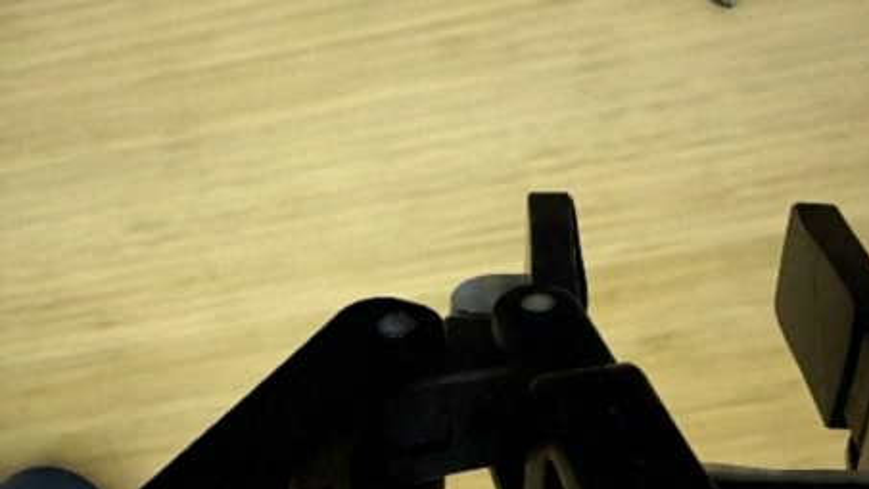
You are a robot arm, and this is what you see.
Is the separation between the point at (261, 87) and the tool tip below 0.2 m? Write 1 for yes and 0 for no.
Answer:
0
Is the separation between the point at (31, 198) and the tool tip below 0.2 m? Write 1 for yes and 0 for no.
Answer:
0
Is the separation between the point at (330, 162) and the tool tip below 0.1 m? Write 1 for yes and 0 for no.
Answer:
0
